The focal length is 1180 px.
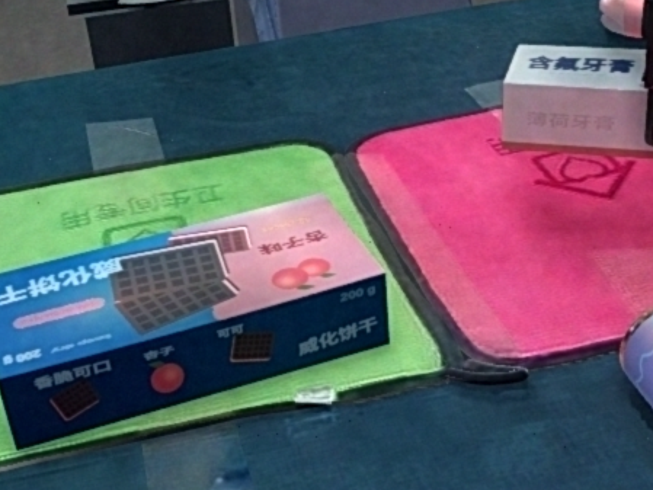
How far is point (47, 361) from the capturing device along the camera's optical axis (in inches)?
23.38

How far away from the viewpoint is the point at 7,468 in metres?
0.602

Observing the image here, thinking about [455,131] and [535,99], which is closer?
[535,99]

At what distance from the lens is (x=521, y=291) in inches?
27.41

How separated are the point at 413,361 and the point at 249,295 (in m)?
0.099

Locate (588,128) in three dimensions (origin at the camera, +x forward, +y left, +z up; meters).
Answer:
(0.679, -0.151, 0.067)

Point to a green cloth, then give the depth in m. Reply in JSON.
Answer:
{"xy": [183, 486], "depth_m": 0.584}

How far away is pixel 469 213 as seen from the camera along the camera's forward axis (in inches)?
30.51

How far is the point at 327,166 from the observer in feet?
2.774

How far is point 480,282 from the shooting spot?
70.7cm

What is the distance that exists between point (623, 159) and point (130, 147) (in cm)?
36.5

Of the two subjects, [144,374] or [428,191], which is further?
[428,191]

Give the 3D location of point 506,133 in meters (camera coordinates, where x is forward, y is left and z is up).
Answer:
(0.696, -0.107, 0.066)

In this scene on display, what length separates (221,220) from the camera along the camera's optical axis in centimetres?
69.4

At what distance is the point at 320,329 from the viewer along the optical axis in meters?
0.640

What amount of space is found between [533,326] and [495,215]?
0.400ft

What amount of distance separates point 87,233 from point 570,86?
0.333m

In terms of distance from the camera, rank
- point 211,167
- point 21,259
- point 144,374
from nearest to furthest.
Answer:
point 144,374
point 21,259
point 211,167
